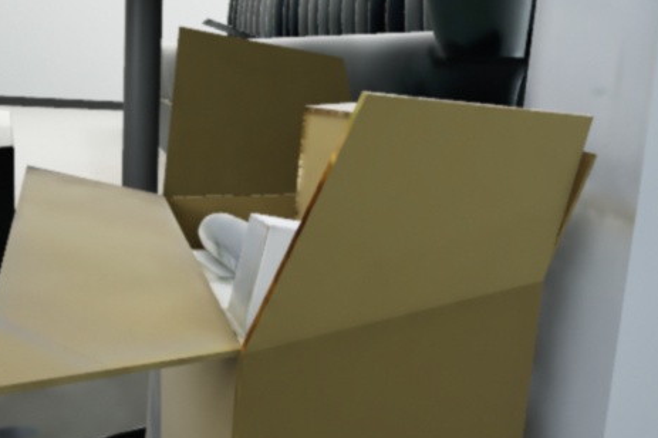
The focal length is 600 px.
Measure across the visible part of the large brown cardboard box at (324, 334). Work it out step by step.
Actual span ≈ 30.2 cm
Edge pixels: (1, 263), (529, 379)
Span in pixels = √((529 − 1)² + (379 − 263)²) = 541 px
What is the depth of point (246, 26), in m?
2.785
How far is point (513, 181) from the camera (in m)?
0.329
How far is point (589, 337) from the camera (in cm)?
42.8
